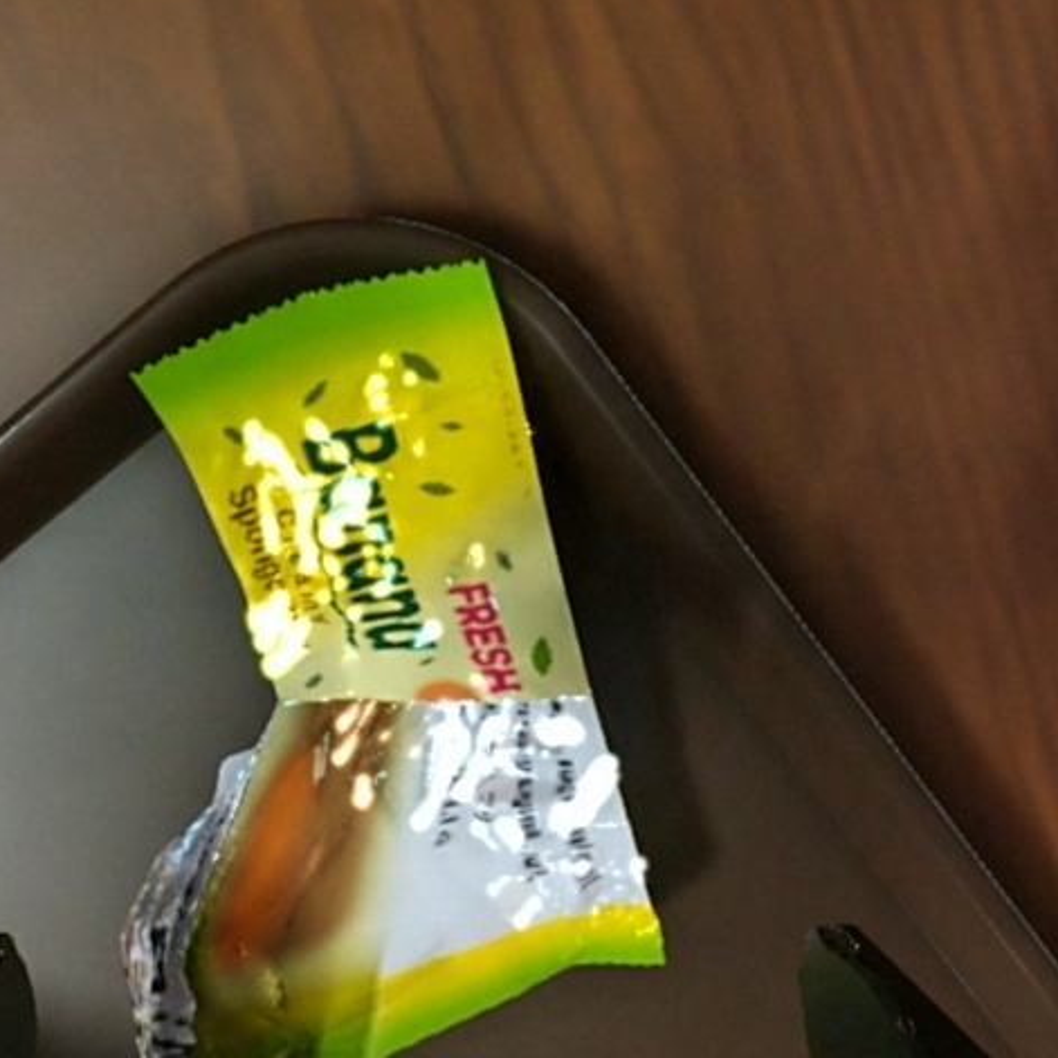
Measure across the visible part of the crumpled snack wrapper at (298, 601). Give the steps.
True span ≈ 12.9 cm
Edges: (228, 330), (413, 1044)
Apparent span = sqrt((413 - 228)^2 + (1044 - 330)^2) = 738 px
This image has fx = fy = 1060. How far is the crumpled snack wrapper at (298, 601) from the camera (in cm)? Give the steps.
Depth = focal length * true span / apparent span = 1060 * 12.9 / 738 = 18.5 cm
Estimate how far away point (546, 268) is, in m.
0.178
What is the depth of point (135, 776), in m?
0.196
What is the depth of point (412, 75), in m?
0.171
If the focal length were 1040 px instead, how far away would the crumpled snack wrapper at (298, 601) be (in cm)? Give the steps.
Depth = focal length * true span / apparent span = 1040 * 12.9 / 738 = 18.2 cm
